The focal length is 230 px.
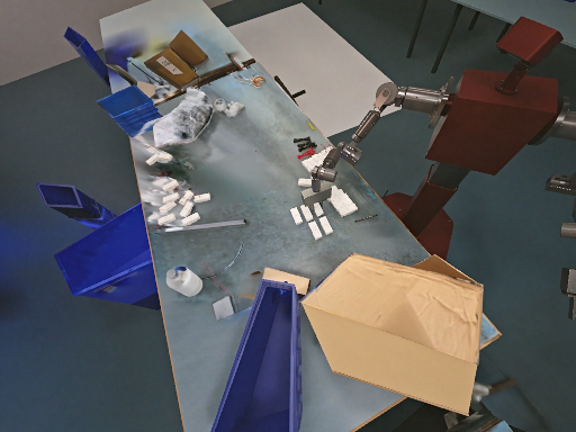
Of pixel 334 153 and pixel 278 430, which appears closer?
pixel 278 430

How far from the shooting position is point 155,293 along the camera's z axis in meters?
1.650

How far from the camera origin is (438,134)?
0.903 meters

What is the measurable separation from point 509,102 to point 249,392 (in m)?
1.310

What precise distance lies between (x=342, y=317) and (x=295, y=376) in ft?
0.715

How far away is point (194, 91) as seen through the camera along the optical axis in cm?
196.2

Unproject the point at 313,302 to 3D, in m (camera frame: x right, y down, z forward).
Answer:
(0.084, 0.286, 0.780)

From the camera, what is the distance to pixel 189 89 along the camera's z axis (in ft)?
6.512

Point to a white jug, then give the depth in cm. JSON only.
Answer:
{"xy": [188, 288], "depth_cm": 107.5}

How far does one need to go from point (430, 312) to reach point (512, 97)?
0.722 meters

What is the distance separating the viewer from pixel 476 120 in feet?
2.633

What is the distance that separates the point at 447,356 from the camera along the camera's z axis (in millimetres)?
676

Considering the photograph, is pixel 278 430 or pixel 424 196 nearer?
pixel 278 430

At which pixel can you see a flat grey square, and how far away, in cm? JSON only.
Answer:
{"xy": [222, 308], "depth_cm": 111.1}

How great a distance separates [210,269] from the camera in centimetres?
120.7

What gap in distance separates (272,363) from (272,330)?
0.411 ft

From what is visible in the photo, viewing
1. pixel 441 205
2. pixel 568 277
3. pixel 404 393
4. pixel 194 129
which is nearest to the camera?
pixel 404 393

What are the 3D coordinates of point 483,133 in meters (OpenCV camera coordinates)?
(0.686, -0.291, 0.825)

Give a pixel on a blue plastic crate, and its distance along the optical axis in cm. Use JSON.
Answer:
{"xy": [269, 377], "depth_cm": 94.6}

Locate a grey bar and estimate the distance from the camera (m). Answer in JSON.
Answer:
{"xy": [173, 228], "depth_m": 1.354}

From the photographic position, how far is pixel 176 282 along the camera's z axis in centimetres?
101.8

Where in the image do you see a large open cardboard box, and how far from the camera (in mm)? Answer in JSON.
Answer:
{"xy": [414, 316], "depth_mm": 720}
